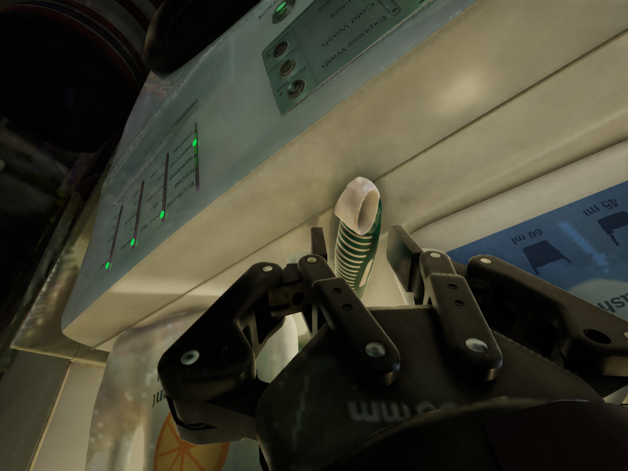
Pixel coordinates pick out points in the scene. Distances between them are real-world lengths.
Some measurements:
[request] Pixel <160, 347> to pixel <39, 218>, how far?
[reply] Approx. 61.3 cm
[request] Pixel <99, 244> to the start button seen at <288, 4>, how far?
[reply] Approx. 22.6 cm
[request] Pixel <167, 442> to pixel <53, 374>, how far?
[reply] Approx. 26.0 cm
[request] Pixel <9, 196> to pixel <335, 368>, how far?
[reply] Approx. 79.6 cm
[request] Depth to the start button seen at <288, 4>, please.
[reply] Approx. 17.5 cm
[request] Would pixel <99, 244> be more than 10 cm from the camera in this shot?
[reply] Yes
